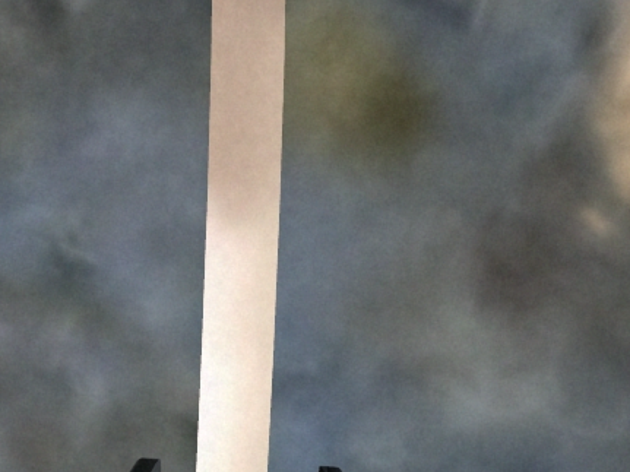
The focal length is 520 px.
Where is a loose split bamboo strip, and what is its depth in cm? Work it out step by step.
Position in the image: (243, 358)
Endpoints: (204, 263), (277, 265)
Span in the image = √((277 - 204)² + (265 - 263)²) = 73 px
True span ≈ 2.2 cm
Distance = focal length · true span / span in the image = 520 · 2.2 / 73 = 15.7 cm
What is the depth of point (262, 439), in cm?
16.0
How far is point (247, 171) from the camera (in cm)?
15.6
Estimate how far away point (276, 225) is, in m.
0.16
